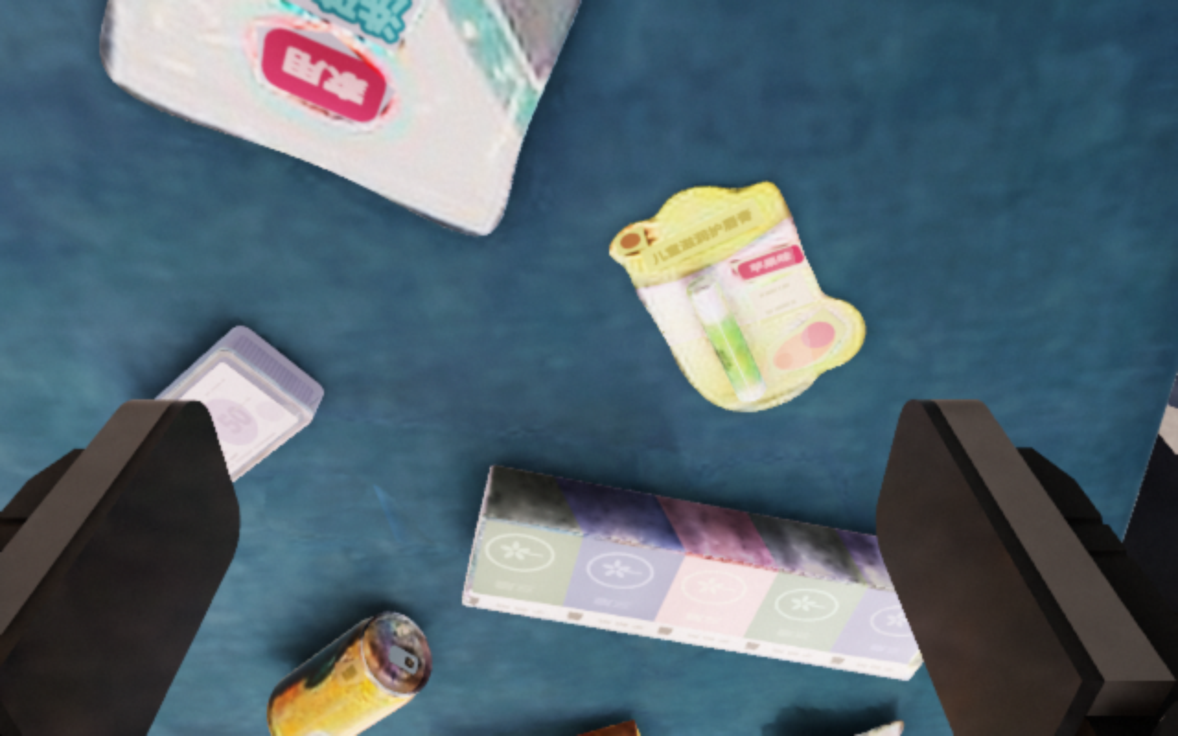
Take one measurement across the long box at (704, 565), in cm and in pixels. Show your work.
Real span: about 8.5 cm
Edges: (690, 643), (715, 506)
Apparent span = sqrt((715 - 690)^2 + (643 - 506)^2) = 139 px
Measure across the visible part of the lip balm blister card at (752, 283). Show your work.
Real span: about 7.9 cm
Edges: (666, 340), (802, 251)
Apparent span = sqrt((802 - 666)^2 + (340 - 251)^2) = 163 px
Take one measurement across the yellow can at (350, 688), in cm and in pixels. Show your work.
Real span: about 5.8 cm
Edges: (322, 649), (375, 722)
Apparent span = sqrt((375 - 322)^2 + (722 - 649)^2) = 90 px
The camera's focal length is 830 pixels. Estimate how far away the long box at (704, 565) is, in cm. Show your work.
Distance from the camera = focal length * real span / apparent span = 830 * 8.5 / 139 = 50.8 cm
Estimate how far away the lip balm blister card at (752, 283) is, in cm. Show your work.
Distance from the camera = focal length * real span / apparent span = 830 * 7.9 / 163 = 40.2 cm
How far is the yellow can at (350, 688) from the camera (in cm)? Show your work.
Distance from the camera = focal length * real span / apparent span = 830 * 5.8 / 90 = 53.5 cm
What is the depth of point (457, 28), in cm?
32.0
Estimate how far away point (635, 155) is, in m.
0.364
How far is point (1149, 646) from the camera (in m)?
0.061
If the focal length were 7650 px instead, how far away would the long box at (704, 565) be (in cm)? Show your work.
Distance from the camera = focal length * real span / apparent span = 7650 * 8.5 / 139 = 467.8 cm
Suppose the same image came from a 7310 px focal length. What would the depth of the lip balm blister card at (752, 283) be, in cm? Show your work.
Distance from the camera = focal length * real span / apparent span = 7310 * 7.9 / 163 = 354.3 cm
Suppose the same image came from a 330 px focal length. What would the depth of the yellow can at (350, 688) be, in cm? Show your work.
Distance from the camera = focal length * real span / apparent span = 330 * 5.8 / 90 = 21.3 cm
